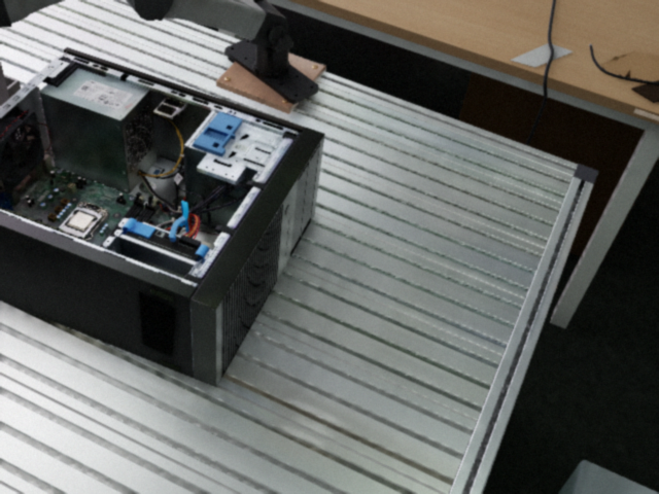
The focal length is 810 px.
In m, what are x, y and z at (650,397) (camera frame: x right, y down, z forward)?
(0.839, 0.394, 2.123)

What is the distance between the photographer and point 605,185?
222.5 cm

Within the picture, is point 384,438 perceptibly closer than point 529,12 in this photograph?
Yes

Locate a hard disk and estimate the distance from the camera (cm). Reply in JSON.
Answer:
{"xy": [158, 238], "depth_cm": 104.7}

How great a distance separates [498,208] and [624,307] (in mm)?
1119

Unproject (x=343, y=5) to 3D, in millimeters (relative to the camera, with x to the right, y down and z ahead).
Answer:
(32, -548, 1843)

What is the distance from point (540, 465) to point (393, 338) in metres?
0.969

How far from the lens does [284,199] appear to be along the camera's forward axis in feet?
3.597

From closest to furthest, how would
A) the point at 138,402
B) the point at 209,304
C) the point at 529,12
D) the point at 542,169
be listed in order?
the point at 209,304 → the point at 138,402 → the point at 542,169 → the point at 529,12

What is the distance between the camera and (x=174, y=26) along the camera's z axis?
5.371 feet

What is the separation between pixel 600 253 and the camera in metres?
2.016

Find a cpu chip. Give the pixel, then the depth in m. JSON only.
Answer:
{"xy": [84, 222], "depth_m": 1.227}

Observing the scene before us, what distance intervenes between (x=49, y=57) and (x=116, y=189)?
40.5 centimetres

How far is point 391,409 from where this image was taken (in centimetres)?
109.8

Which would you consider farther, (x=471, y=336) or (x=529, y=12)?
(x=529, y=12)

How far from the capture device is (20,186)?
1263mm

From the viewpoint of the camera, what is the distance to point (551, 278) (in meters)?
1.286

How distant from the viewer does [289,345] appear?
1.150m

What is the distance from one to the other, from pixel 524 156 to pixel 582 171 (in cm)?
10.5
